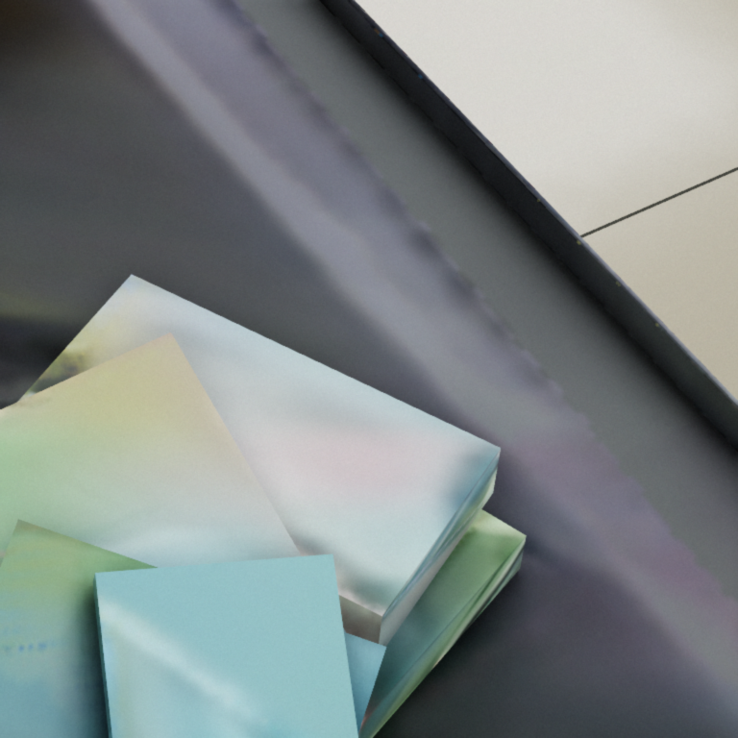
Which has more distance from the camera: the surface at column 207, row 114 or the surface at column 115, row 657?
surface at column 207, row 114
Which has more distance from the camera: the surface at column 441, row 12 or the surface at column 33, row 675?
surface at column 441, row 12
Which has more distance from the camera: the surface at column 665, row 279 or the surface at column 430, row 185?
surface at column 665, row 279
i need the depth for the surface at column 419, row 285
Answer in inches. Leave out the unit.
22.3
Distance, the surface at column 115, row 657 to the surface at column 33, row 675? Answer in inches. Leave out the unit.
0.6
